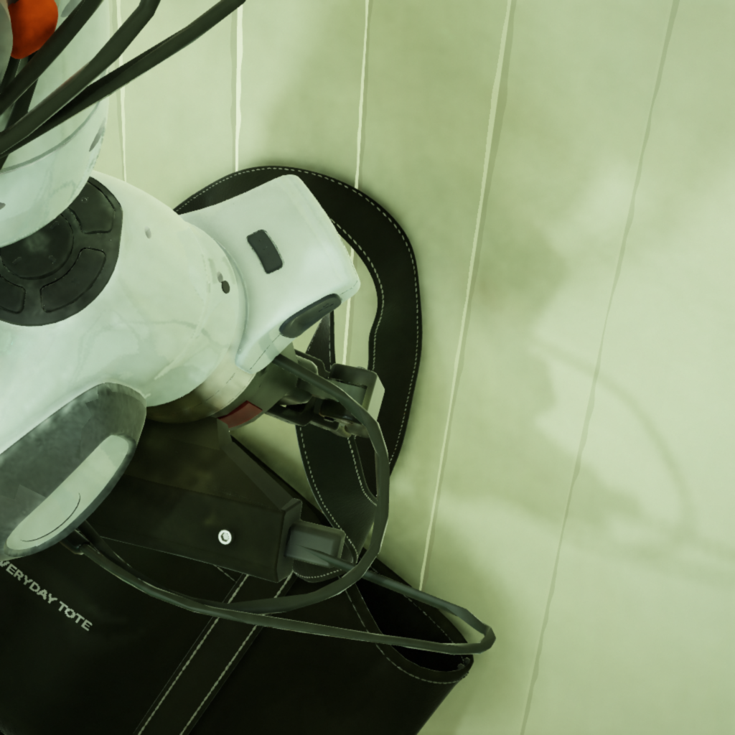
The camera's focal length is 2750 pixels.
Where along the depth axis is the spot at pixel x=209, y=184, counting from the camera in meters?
1.58 m

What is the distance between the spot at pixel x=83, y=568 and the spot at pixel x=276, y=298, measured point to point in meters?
0.61 m

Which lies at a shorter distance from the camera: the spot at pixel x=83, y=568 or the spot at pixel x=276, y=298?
The spot at pixel x=276, y=298

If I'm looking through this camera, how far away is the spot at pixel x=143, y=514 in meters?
1.27 m

